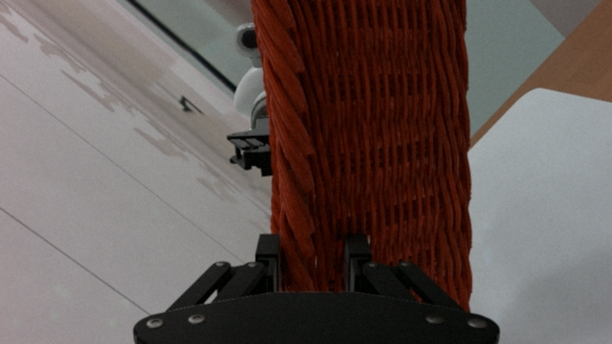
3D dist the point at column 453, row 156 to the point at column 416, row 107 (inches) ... 1.1
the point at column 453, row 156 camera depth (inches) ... 8.4
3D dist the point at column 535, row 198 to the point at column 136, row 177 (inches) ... 28.5
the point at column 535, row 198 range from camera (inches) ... 24.1
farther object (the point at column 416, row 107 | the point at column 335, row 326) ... point at column 416, row 107
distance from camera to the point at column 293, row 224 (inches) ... 7.2
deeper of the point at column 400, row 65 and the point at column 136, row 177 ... point at column 136, row 177
